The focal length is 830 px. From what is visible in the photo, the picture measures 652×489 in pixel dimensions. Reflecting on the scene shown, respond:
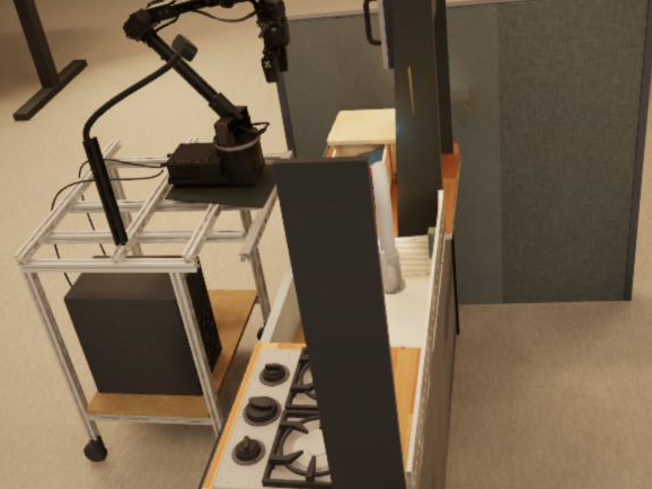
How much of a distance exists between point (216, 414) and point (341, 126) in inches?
26.54

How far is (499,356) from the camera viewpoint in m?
2.06

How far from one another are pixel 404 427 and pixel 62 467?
1079mm

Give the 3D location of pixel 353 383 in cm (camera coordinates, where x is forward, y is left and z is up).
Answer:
(94.0, -3.1, -15.7)

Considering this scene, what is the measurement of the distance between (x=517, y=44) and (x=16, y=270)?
1.75m

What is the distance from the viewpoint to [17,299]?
8.390 feet

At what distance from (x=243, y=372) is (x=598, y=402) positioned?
87.2 centimetres

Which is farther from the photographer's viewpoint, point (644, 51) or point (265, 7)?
point (644, 51)

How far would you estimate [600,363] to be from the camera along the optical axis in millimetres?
1997

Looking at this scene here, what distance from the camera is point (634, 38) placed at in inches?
70.44

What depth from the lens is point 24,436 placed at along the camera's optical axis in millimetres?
2048

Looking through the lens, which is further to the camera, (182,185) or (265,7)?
(182,185)

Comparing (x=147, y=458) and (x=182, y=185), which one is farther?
(x=147, y=458)

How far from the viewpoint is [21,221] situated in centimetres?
296.8

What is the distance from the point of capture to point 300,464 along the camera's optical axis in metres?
1.14

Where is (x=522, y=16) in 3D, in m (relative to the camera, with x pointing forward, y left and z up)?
(1.793, -0.428, 0.496)

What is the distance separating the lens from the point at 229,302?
6.913 ft
